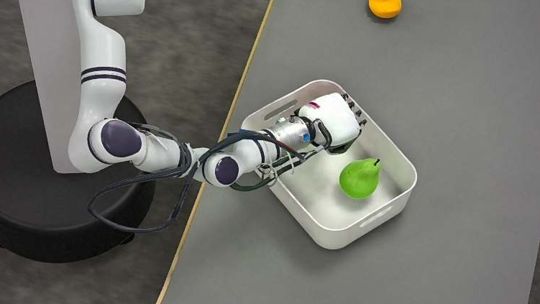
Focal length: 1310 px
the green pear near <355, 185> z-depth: 2.3 m.
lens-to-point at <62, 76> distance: 2.7 m.
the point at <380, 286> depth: 2.3 m.
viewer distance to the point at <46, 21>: 2.6 m.
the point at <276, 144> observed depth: 2.1 m.
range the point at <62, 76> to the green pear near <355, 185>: 0.7 m.
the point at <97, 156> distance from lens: 2.0 m.
